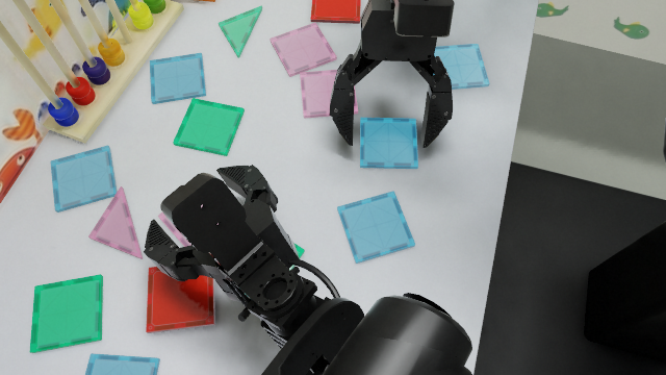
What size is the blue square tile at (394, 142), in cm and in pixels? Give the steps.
Actual size ~ 7.5 cm
Edge pixels: (360, 142), (417, 142)
Size in pixels = 417 - 360 = 57 px
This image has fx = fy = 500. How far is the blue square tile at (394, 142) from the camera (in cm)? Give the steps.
Distance from the camera = focal length * actual size / size in pixels = 500 * 7.5 / 57 = 65.8 cm
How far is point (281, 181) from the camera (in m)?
0.640
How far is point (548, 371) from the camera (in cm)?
95.0
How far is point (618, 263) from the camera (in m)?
0.913
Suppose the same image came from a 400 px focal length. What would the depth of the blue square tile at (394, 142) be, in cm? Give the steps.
Distance from the camera = focal length * actual size / size in pixels = 400 * 7.5 / 57 = 52.6 cm
